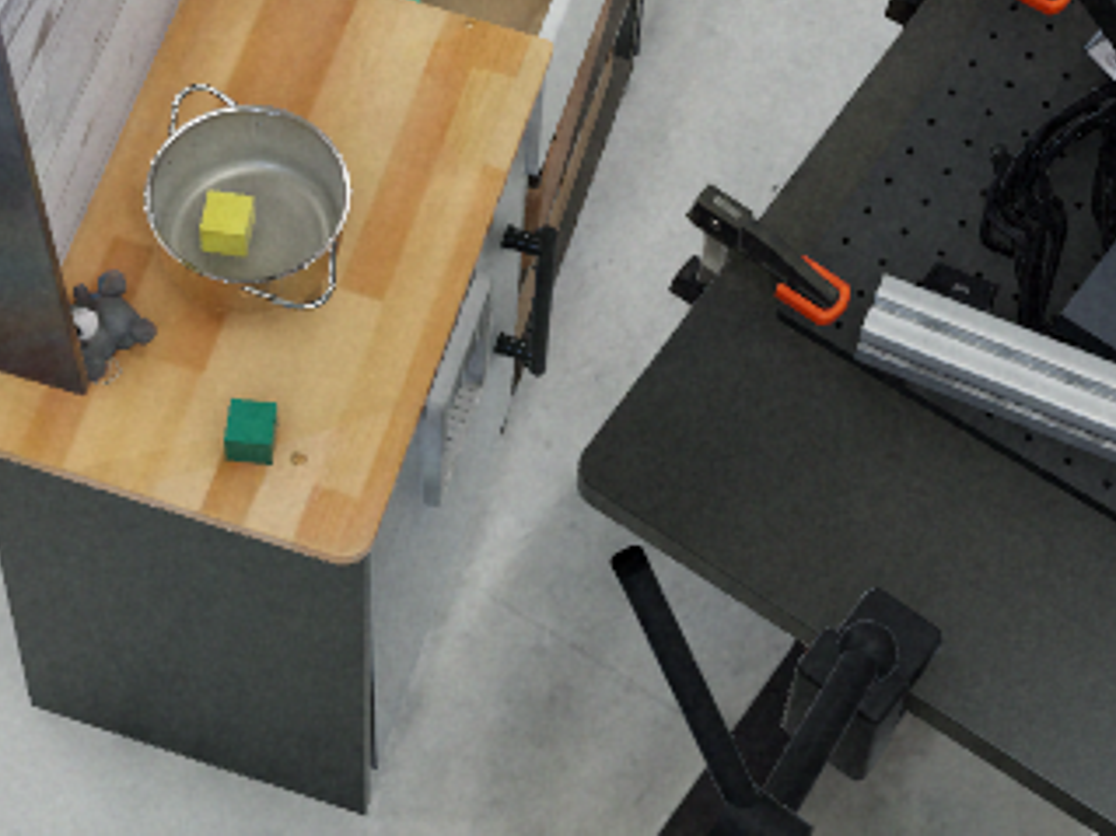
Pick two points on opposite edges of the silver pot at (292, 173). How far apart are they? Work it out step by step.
Real size ≈ 13.3 cm
Edges: (217, 307), (280, 108)
Apparent size = √((280 − 217)² + (307 − 108)²) = 209 px
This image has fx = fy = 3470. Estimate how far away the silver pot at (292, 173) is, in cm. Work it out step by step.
Distance from the camera = focal length × real size / apparent size = 3470 × 13.3 / 209 = 220.8 cm
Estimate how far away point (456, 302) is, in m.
2.196
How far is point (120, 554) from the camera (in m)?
2.342
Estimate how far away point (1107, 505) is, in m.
1.961
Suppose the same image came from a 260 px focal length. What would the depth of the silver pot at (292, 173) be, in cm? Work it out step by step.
Distance from the camera = focal length × real size / apparent size = 260 × 13.3 / 209 = 16.5 cm
